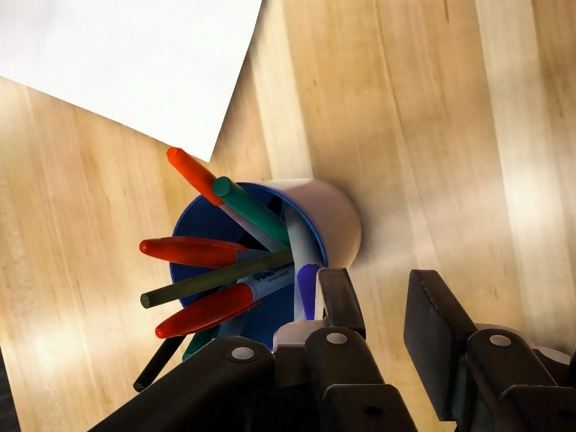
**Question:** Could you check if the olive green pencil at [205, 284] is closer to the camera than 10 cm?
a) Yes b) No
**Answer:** b

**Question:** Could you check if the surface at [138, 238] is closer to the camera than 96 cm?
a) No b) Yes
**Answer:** b

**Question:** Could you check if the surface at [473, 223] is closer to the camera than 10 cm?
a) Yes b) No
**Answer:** b

